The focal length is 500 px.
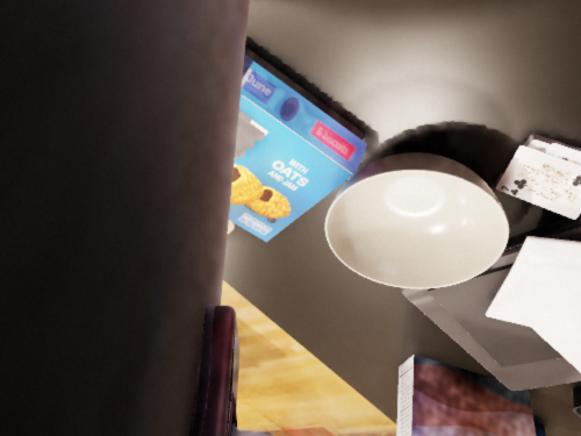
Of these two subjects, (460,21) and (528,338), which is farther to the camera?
(528,338)

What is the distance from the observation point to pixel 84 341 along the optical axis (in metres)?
0.063

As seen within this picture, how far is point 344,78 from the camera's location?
0.437 m

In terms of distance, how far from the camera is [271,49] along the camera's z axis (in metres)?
0.429

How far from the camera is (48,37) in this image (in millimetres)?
77

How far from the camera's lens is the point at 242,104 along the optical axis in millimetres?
428

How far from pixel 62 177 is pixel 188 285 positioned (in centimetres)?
3.8

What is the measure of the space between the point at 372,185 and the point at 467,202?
0.307 feet

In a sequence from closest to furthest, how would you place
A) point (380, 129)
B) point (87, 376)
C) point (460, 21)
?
point (87, 376)
point (460, 21)
point (380, 129)

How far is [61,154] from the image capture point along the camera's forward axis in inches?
2.75

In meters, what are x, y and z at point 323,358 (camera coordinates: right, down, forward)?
(0.053, 0.227, 0.815)

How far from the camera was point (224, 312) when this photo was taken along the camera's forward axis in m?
0.109

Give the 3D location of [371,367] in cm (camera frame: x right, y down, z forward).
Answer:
(12.9, 23.9, 80.8)

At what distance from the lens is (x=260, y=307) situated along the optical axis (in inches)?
29.02

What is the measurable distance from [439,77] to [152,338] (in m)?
0.395

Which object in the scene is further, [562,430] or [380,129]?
[562,430]

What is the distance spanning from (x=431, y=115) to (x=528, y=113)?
0.257ft
